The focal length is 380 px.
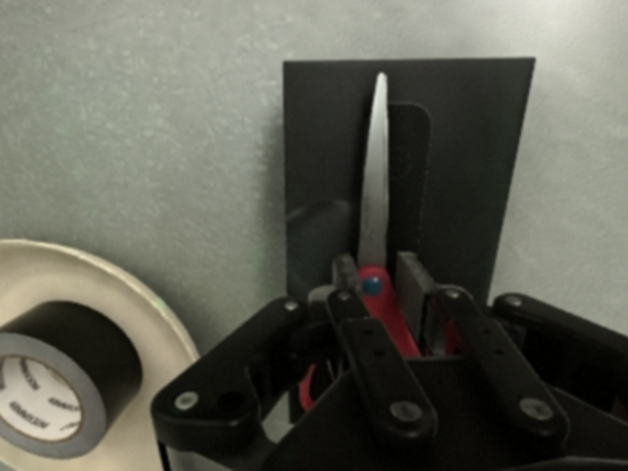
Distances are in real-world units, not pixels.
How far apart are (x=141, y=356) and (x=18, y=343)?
0.280 feet

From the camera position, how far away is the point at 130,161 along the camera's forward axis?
0.868 feet

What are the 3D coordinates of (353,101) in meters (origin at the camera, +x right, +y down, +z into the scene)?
(0.016, -0.056, 0.165)

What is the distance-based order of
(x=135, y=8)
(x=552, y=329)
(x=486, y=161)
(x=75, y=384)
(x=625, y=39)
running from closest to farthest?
(x=552, y=329) < (x=486, y=161) < (x=625, y=39) < (x=135, y=8) < (x=75, y=384)

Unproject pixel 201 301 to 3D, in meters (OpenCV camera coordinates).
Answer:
(-0.090, 0.054, 0.293)

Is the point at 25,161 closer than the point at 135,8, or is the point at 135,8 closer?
the point at 135,8

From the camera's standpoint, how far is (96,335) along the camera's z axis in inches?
10.99

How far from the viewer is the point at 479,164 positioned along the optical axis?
16.6cm

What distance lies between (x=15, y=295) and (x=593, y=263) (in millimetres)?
434

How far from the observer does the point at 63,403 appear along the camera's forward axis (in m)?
0.32

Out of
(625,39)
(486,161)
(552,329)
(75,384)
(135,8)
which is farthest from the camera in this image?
(75,384)

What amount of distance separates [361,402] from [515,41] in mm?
221

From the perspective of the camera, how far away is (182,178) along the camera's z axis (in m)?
0.26

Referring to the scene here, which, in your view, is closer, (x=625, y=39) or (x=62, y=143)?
(x=625, y=39)

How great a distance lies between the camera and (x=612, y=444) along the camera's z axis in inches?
2.84

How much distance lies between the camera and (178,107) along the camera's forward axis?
0.820ft

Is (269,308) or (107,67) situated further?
(107,67)

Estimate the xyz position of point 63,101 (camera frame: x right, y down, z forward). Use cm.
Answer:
(-17.0, -9.0, 25.8)

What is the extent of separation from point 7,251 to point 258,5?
25.3cm

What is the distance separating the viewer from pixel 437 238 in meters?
0.18

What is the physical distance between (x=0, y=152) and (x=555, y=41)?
0.37 meters

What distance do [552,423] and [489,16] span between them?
218mm

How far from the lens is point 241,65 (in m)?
0.24
